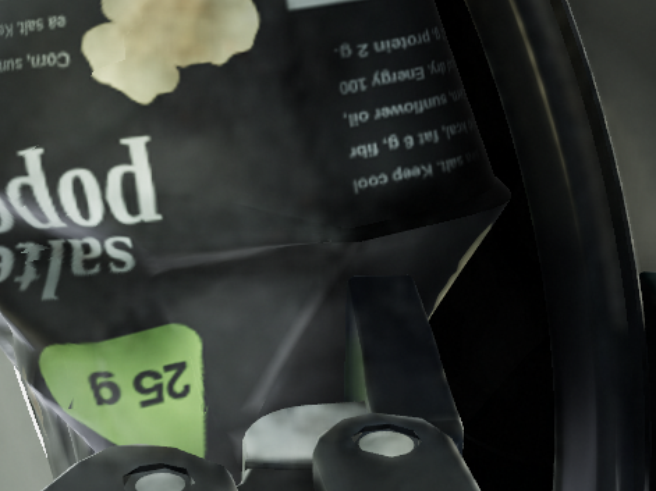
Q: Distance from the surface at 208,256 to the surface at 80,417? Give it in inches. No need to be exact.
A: 1 inch
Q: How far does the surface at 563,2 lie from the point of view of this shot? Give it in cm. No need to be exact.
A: 15 centimeters
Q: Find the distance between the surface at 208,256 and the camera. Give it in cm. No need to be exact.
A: 18 centimeters
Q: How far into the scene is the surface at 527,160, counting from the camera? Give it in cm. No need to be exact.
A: 16 centimeters
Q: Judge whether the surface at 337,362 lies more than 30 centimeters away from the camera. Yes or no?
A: No
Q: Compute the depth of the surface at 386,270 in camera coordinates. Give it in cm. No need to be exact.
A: 19 centimeters
